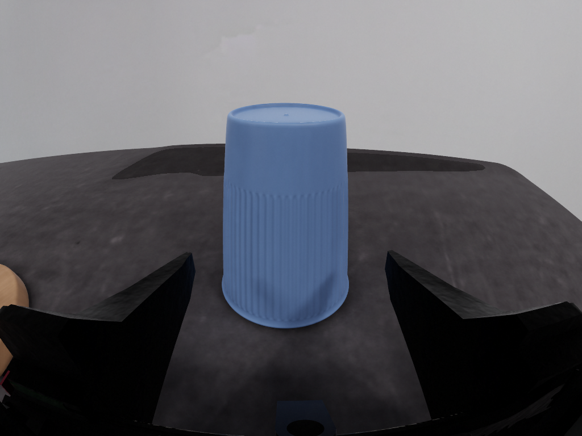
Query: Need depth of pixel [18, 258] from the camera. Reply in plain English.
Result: Its depth is about 196 millimeters.
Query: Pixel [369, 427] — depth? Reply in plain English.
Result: Roughly 109 millimeters.
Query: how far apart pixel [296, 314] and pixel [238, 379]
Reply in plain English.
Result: That's roughly 48 millimeters.
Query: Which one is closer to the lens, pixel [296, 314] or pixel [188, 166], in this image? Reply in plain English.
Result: Pixel [296, 314] sits closer.
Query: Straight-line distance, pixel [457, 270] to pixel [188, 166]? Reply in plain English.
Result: Looks like 345 millimeters.
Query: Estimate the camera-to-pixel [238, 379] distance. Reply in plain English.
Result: The depth is 132 millimeters.
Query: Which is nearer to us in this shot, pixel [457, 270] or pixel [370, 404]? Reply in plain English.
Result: The closer one is pixel [370, 404].
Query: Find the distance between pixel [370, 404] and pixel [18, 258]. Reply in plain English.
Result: 310 millimeters or so.
